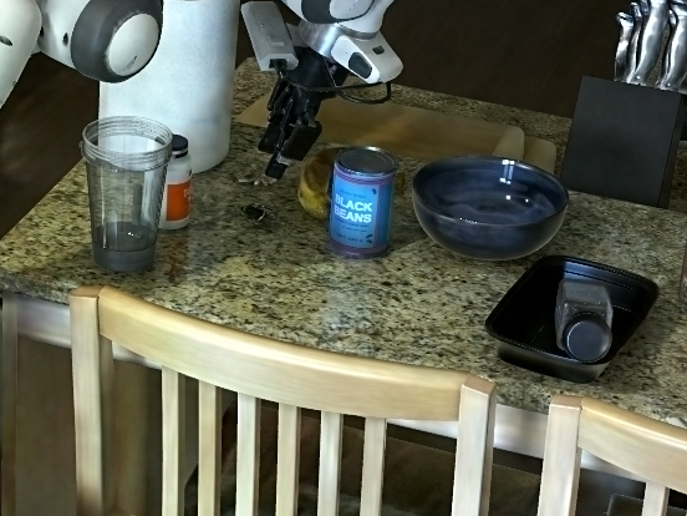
Out of the spot at (x=149, y=309) and the knife @ (x=660, y=23), which one is the farther away? Tell me briefly.
Probably the knife @ (x=660, y=23).
From where this photo was taken, how far away is the dark blue bowl @ (x=522, y=197) (metres)? Tell me briefly.
2.81 m.
distance from camera to the spot at (x=273, y=273) (metres)? Tell me briefly.
2.65 m from the camera.
In this picture, how far from the camera is the spot at (x=402, y=465) (metres)? Tell me briefly.
Close to 2.92 m.
how much further back is the spot at (x=223, y=436) compared to the spot at (x=276, y=391)
(in metres) Tell me briefly.
Approximately 0.60 m.
